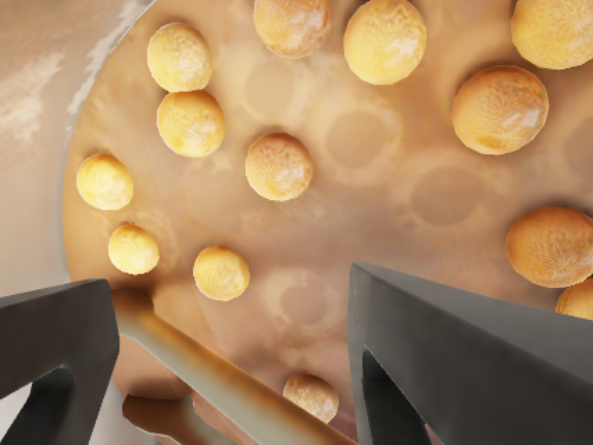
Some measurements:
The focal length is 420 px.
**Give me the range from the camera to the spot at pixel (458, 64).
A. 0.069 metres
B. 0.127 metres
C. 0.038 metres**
B

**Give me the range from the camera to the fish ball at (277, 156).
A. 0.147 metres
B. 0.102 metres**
A

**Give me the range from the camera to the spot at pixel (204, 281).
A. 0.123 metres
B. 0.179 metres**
B

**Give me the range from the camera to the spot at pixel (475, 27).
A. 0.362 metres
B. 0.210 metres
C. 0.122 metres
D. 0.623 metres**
C

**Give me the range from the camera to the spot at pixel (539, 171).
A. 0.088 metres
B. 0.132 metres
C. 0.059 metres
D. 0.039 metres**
B

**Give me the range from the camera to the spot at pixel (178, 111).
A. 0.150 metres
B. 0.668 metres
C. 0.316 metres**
A

